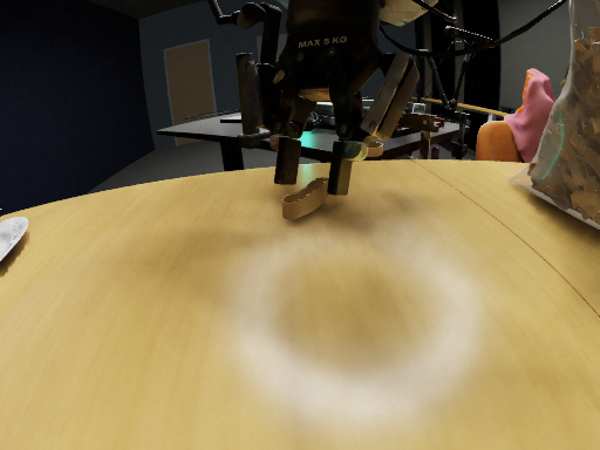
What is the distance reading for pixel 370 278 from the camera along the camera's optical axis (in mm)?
117

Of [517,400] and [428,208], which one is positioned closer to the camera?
[517,400]

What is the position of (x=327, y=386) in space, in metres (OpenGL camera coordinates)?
(0.009, -0.051, -0.072)

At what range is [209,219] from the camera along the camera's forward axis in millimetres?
180

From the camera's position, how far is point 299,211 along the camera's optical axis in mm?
171

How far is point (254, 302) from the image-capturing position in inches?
4.25

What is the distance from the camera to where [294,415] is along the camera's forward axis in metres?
0.064

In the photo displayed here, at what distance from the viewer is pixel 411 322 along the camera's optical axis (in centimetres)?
9.2

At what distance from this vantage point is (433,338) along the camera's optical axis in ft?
0.274

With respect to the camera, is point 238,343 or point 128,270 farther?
point 128,270

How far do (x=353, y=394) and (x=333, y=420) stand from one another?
0.011 meters

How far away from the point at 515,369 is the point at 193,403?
112 millimetres

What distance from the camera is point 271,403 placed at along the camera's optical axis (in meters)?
0.068

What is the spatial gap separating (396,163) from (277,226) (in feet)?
0.590

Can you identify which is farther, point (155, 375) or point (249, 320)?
point (249, 320)

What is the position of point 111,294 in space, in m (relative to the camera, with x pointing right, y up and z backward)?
(-0.100, -0.037, -0.111)

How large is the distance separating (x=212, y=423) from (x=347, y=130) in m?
0.167
